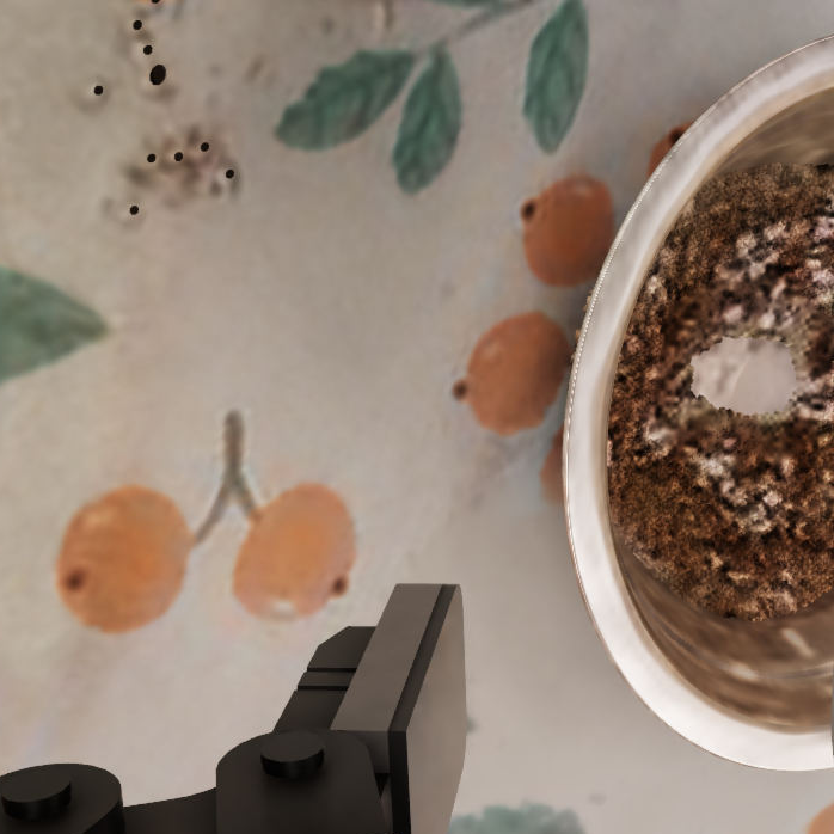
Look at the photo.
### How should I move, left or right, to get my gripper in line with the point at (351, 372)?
Left

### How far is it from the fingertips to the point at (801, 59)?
117 millimeters

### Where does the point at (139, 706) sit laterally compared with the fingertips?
84 millimeters left

